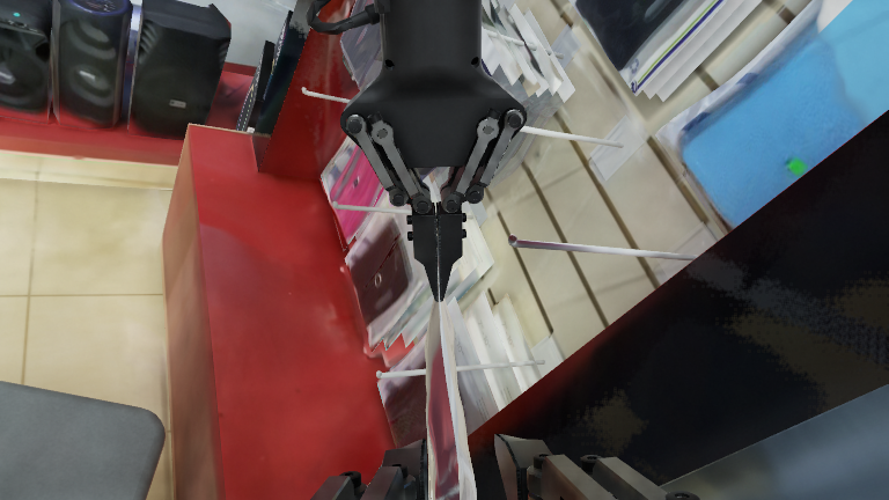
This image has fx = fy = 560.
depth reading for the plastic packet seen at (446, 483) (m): 0.25
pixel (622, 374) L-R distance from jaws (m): 0.14 to the right
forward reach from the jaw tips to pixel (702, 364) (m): 0.15
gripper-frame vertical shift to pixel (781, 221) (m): 0.10 up
